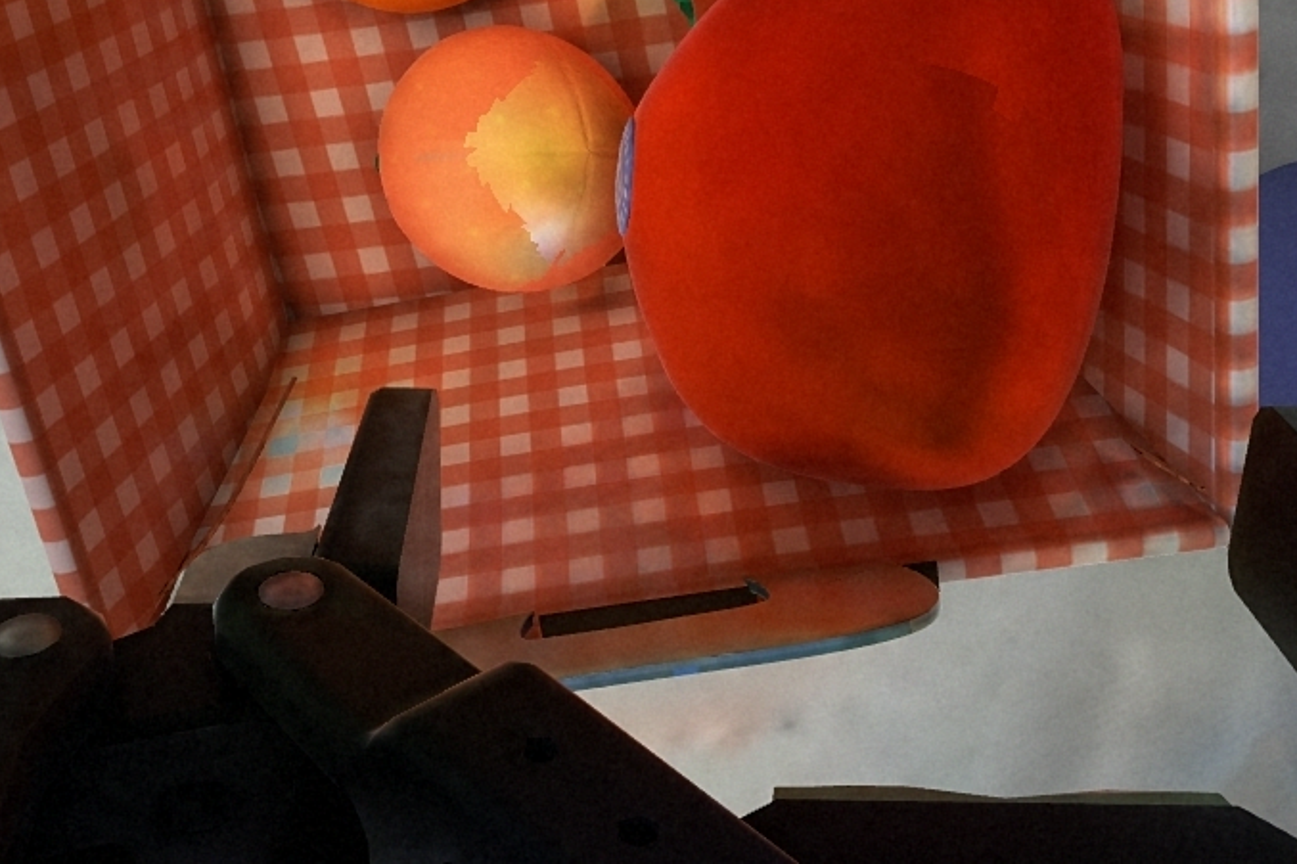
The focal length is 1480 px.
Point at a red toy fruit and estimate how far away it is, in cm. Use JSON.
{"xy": [897, 221], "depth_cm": 17.9}
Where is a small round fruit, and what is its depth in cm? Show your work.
Location: (510, 205)
Edges: (492, 288), (514, 26)
Apparent size = sqrt((514 - 492)^2 + (288 - 26)^2) = 263 px
Real size: about 4.4 cm
Distance = focal length * real size / apparent size = 1480 * 4.4 / 263 = 24.8 cm
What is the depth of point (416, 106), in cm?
24.4
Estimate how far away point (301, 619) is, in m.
0.107
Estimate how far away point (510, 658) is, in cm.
19.7
